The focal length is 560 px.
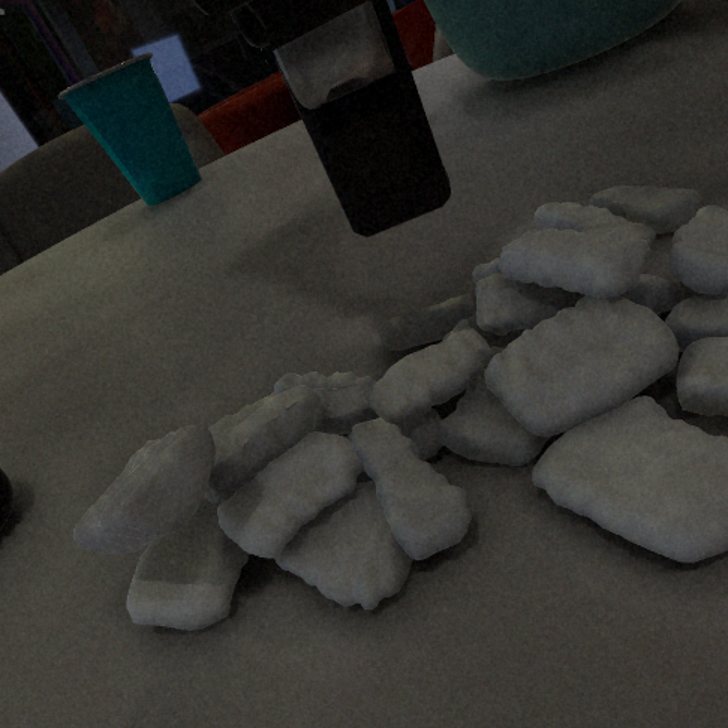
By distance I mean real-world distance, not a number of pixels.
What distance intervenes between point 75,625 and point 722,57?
12.00 inches

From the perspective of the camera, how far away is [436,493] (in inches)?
3.34

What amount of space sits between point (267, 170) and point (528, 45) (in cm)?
23.7

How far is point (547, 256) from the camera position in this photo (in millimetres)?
104

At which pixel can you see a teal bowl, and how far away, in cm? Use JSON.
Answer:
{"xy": [502, 2], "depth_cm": 30.5}

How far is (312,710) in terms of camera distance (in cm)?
7.6

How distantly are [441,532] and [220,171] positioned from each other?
1.909ft

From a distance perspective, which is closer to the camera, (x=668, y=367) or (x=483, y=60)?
(x=668, y=367)

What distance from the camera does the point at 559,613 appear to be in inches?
2.90

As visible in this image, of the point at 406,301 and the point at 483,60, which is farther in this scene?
the point at 483,60

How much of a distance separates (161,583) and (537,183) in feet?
0.592

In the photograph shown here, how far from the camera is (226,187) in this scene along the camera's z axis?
48.9cm

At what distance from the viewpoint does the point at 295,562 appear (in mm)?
90

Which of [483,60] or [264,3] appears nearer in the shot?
[264,3]

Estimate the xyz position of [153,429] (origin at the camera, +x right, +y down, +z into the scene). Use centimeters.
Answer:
(-6.3, 2.0, 16.8)

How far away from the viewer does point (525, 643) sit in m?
0.072

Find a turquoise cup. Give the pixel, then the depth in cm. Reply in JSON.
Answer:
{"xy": [141, 150], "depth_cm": 54.6}

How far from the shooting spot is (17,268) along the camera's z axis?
0.613 meters

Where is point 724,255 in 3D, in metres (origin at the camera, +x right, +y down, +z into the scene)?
(0.063, -0.019, 0.098)
